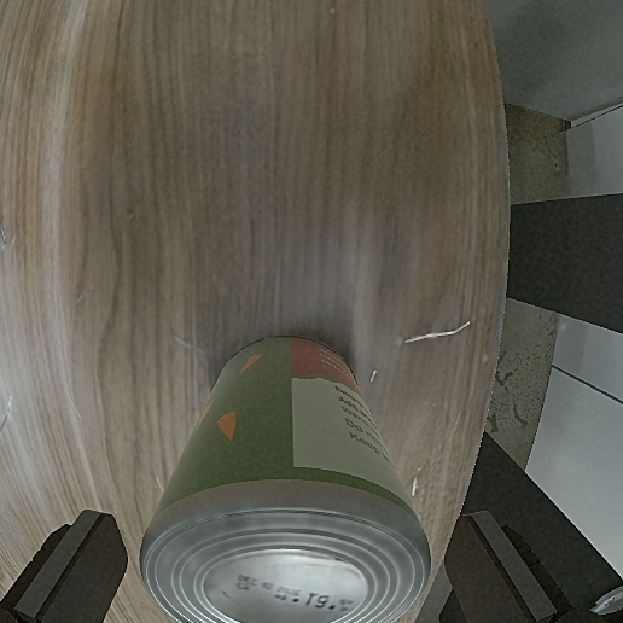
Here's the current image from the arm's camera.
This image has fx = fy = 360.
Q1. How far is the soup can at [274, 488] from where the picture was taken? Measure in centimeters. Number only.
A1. 5.6

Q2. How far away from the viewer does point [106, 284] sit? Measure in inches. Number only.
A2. 5.7

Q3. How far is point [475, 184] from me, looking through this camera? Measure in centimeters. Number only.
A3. 14.5

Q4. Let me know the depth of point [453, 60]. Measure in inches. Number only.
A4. 5.2

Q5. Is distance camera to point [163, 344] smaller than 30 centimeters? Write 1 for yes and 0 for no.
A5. 1

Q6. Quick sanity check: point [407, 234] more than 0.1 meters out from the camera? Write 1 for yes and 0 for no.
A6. 1

